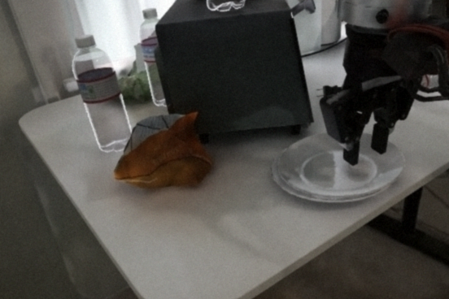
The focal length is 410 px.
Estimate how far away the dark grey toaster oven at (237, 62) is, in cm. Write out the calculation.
Physical size ≈ 22.9 cm
Edges: (157, 70), (300, 56)
Apparent size = √((300 − 157)² + (70 − 56)²) = 144 px
Depth = focal length × physical size / apparent size = 410 × 22.9 / 144 = 65.2 cm
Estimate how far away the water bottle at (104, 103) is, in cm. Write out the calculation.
Physical size ≈ 17.6 cm
Edges: (86, 47), (120, 150)
Apparent size = √((120 − 86)² + (150 − 47)²) = 108 px
Depth = focal length × physical size / apparent size = 410 × 17.6 / 108 = 66.8 cm
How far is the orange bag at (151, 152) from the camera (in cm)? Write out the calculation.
Physical size ≈ 12.4 cm
Edges: (122, 155), (203, 147)
Apparent size = √((203 − 122)² + (155 − 147)²) = 81 px
Depth = focal length × physical size / apparent size = 410 × 12.4 / 81 = 62.8 cm
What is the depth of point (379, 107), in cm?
49.5
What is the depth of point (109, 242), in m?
0.508
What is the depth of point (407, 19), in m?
0.399
